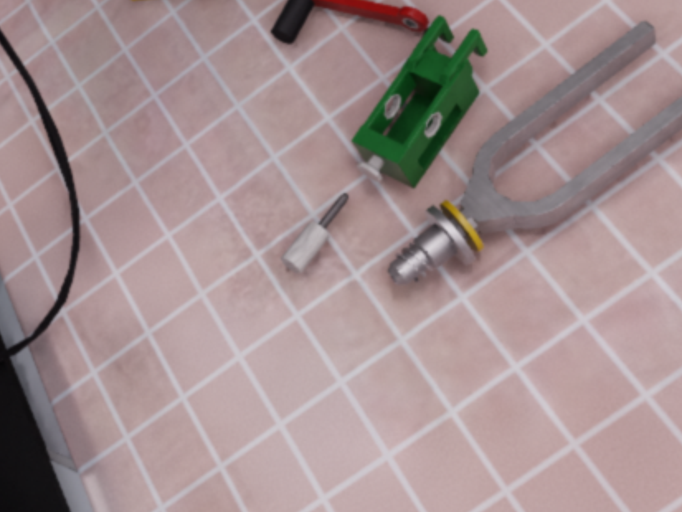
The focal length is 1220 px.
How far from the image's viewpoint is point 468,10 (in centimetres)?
70.9

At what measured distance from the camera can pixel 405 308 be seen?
0.65 m

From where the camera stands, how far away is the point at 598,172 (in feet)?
2.04

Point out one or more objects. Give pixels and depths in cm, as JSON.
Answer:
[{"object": "lever", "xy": [293, 23], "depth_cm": 73.2}, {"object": "fork", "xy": [440, 240], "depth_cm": 62.6}]

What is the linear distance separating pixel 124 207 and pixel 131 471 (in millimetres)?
166

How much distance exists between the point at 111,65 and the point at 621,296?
365 millimetres

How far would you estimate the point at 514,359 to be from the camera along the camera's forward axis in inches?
24.34

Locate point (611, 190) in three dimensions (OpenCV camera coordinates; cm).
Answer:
(13.5, -3.3, 63.6)

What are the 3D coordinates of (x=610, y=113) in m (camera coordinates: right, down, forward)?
(0.139, -0.075, 0.654)

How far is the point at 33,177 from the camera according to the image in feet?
2.53

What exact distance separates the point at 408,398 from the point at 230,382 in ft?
0.33

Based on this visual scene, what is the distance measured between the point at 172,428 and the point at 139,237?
12.5 cm

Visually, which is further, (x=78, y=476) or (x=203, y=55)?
(x=203, y=55)

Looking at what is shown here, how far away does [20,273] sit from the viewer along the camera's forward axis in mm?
745

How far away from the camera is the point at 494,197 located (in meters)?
0.63

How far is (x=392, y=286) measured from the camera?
656 mm
